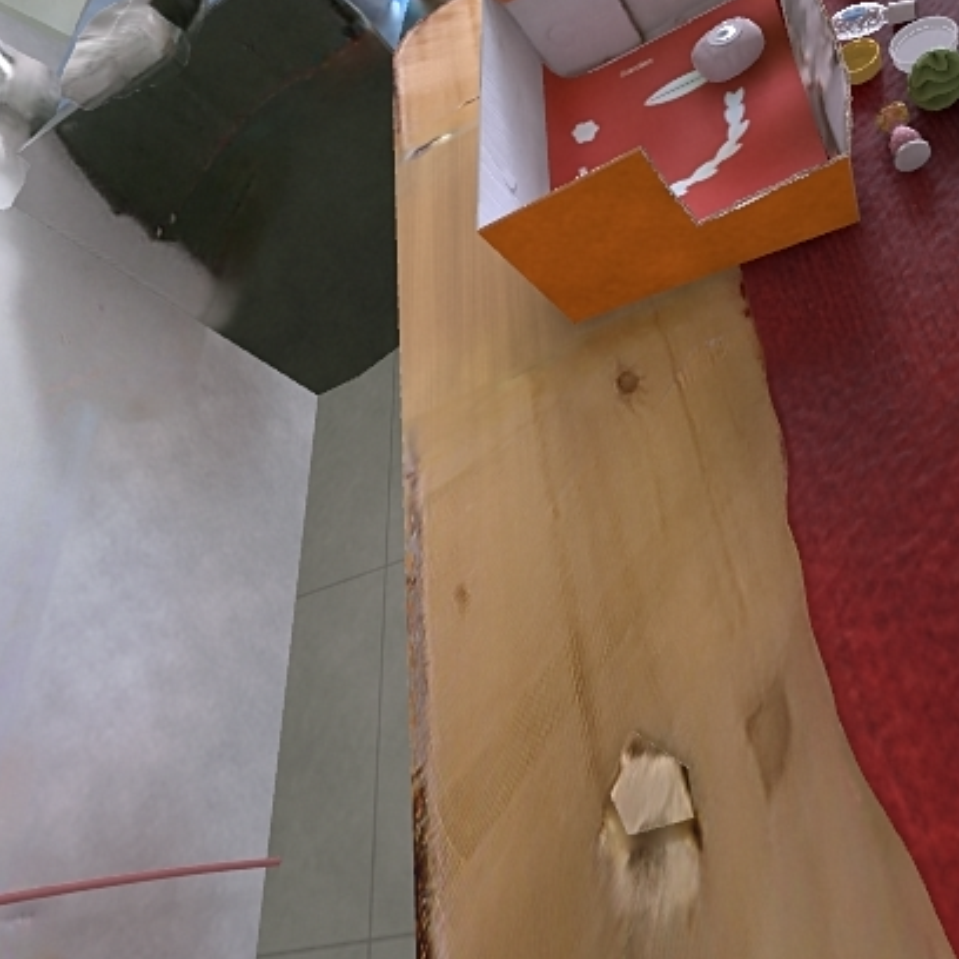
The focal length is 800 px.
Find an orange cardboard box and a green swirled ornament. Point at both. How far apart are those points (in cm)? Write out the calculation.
Orange cardboard box: pixel (555, 8), depth ≈ 67.7 cm
Green swirled ornament: pixel (943, 64), depth ≈ 48.9 cm
Gap in the image plane ≈ 27.3 cm
Depth gap = 67.7 - 48.9 = 18.8 cm
Distance = √(gap in the image plane² + depth gap²) = √(27.3² + 18.8²) = 33.1 cm
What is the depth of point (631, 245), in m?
0.517
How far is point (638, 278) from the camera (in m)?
0.544
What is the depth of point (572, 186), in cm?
47.3
